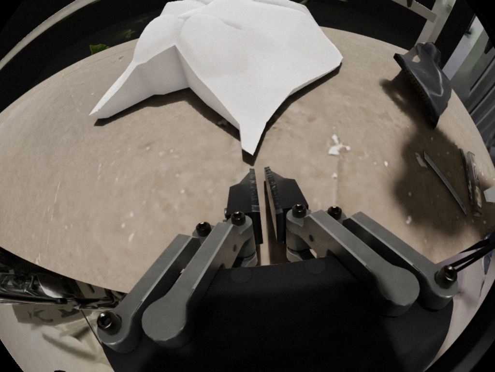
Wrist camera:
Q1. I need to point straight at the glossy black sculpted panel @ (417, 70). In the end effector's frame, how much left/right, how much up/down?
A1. 23.2 centimeters to the right, 12.1 centimeters up

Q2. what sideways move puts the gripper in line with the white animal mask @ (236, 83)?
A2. 1.6 centimeters to the left

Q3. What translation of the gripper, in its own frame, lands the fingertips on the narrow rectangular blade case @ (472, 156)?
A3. 29.0 centimeters to the right, 2.6 centimeters up, 1.1 centimeters forward

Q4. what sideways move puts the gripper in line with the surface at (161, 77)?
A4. 8.8 centimeters to the left

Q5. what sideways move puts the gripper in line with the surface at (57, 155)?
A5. 22.7 centimeters to the left

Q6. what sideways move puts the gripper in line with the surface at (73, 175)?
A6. 18.0 centimeters to the left

